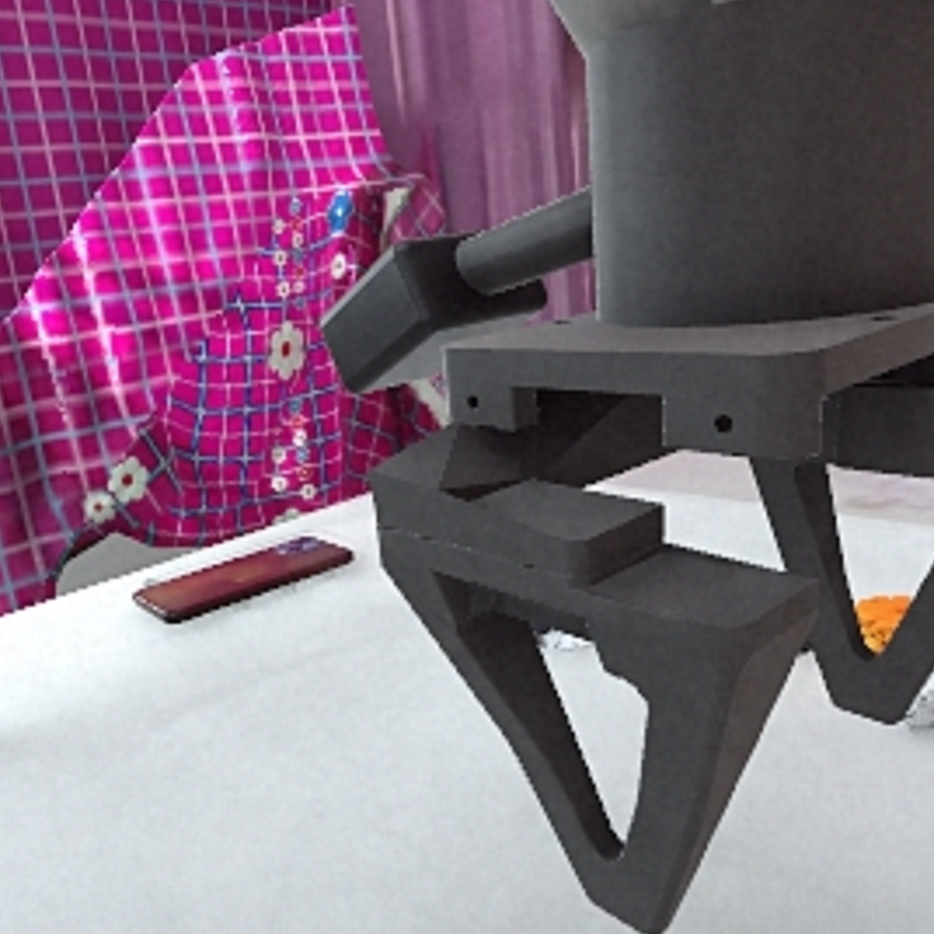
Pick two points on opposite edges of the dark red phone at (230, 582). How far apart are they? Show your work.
Real span ≈ 16.2 cm
Endpoints: (146, 610), (337, 547)
Apparent span = sqrt((337 - 146)^2 + (610 - 547)^2) = 201 px
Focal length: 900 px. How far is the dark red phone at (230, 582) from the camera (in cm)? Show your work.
Distance = focal length * real span / apparent span = 900 * 16.2 / 201 = 72.5 cm
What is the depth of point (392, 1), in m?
1.312
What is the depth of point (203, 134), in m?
1.229
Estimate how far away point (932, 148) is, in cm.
12.8
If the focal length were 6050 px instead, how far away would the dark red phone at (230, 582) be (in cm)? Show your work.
Distance = focal length * real span / apparent span = 6050 * 16.2 / 201 = 487.6 cm
